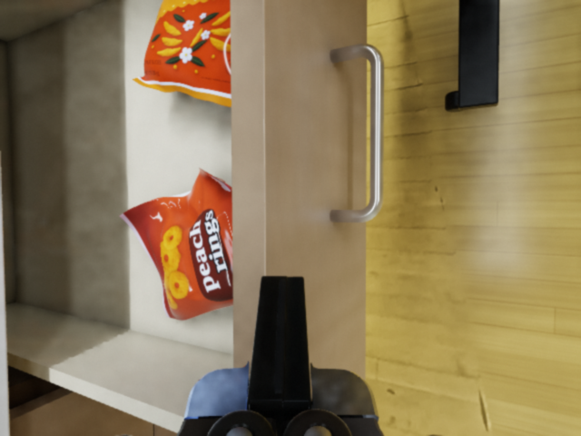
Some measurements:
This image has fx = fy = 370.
From the viewpoint of this photo, point <174, 171> is 14.2 inches away.
Between point <20, 77> and point <97, 107>, the one that lies farther from the camera is point <20, 77>.
Point <225, 6> appears at a camera distance of 10.8 inches.
Comparing how far point <362, 338> and point <207, 328> are from the camera, the nearer is point <362, 338>.
In this image, the depth of point <103, 153> is roughly 16.1 inches.
The segment joining point <97, 107> and point <174, 171> has a length of 5.5 inches.
Going straight from point <20, 77> to point <103, 153> covers 7.9 inches.
